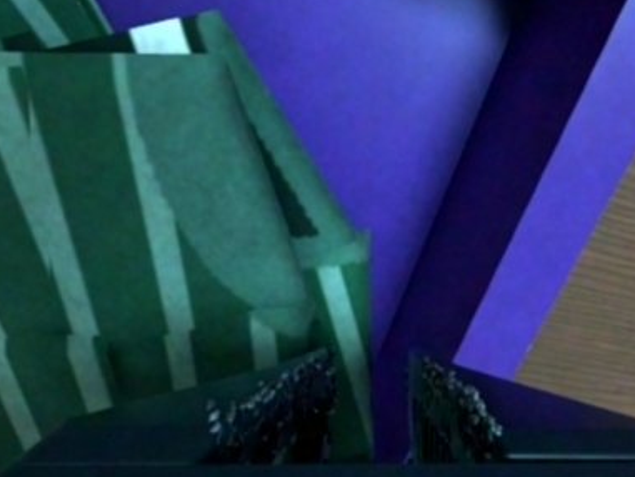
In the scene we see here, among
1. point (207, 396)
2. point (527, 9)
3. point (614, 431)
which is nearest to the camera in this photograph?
point (614, 431)

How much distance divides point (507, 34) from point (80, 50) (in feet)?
0.47

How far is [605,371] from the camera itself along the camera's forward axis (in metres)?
0.21

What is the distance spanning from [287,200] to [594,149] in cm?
8.8

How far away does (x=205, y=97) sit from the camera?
0.337 ft

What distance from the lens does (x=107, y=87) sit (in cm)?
10.1

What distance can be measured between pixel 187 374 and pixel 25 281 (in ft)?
0.17

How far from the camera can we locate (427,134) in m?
0.16

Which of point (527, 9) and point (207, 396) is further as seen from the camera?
point (527, 9)

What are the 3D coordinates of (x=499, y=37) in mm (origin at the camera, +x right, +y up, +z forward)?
(75, 82, 139)

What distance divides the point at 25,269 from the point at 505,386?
0.415 feet

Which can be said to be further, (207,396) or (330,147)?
(330,147)

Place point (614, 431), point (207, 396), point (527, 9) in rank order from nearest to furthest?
1. point (614, 431)
2. point (207, 396)
3. point (527, 9)

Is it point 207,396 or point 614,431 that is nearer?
point 614,431

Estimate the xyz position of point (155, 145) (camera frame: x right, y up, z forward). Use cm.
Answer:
(-3.9, 2.5, 10.8)

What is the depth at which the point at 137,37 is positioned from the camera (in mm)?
100

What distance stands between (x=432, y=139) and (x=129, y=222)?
11.5 cm

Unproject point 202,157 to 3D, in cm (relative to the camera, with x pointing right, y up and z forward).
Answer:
(-2.8, 2.3, 11.0)

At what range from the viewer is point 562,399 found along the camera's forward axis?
0.05m

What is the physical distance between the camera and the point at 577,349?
0.20 metres

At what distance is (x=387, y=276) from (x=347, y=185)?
0.162 ft

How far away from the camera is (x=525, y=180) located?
10.3 cm

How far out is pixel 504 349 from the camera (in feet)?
0.40
